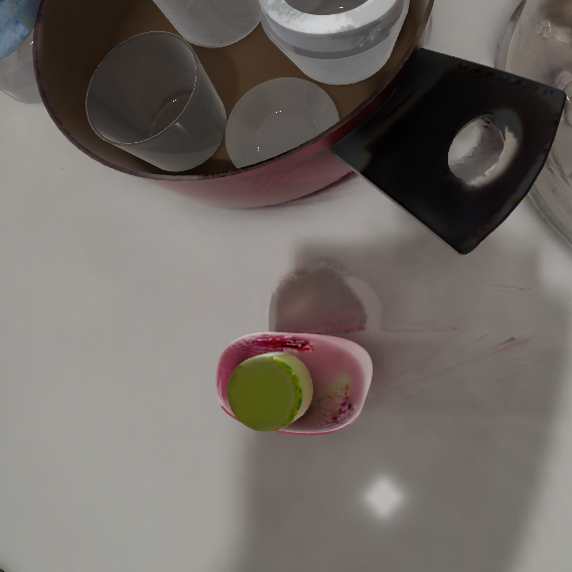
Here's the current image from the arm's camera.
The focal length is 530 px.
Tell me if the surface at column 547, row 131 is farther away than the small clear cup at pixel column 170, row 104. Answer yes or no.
no

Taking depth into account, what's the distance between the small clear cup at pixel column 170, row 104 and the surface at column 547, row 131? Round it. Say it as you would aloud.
nineteen centimetres

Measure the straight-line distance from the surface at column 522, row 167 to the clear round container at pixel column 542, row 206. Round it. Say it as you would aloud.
seven centimetres

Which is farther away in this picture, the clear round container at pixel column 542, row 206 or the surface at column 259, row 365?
the clear round container at pixel column 542, row 206

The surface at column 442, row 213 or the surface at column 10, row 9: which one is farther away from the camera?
the surface at column 10, row 9

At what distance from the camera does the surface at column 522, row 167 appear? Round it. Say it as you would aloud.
sixteen centimetres

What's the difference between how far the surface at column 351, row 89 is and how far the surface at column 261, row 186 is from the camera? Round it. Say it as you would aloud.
five centimetres

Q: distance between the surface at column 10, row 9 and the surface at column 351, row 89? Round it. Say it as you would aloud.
eighteen centimetres

